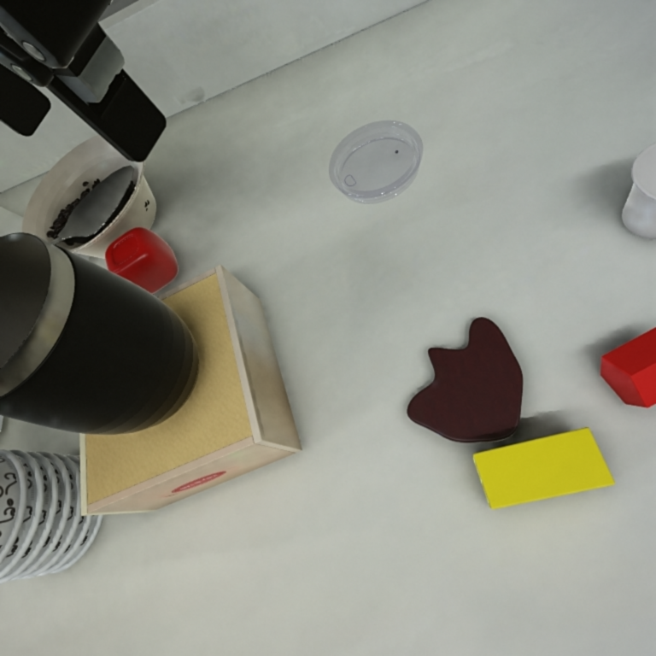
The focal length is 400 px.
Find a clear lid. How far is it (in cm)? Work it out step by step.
Location: (384, 156)
Opposite edges: (344, 194), (411, 127)
Size in pixels = √((411 − 344)² + (194 − 127)²) = 95 px
True size ≈ 8.1 cm
Depth = focal length × true size / size in pixels = 400 × 8.1 / 95 = 34.1 cm
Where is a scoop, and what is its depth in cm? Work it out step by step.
Location: (86, 223)
Opposite edges: (70, 237), (132, 167)
Size in pixels = √((132 − 70)² + (237 − 167)²) = 94 px
True size ≈ 9.4 cm
Depth = focal length × true size / size in pixels = 400 × 9.4 / 94 = 40.0 cm
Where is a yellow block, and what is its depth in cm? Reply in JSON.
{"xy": [500, 466], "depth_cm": 21.3}
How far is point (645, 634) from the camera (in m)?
0.193
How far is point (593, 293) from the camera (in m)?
0.258
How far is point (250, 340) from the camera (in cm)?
27.7
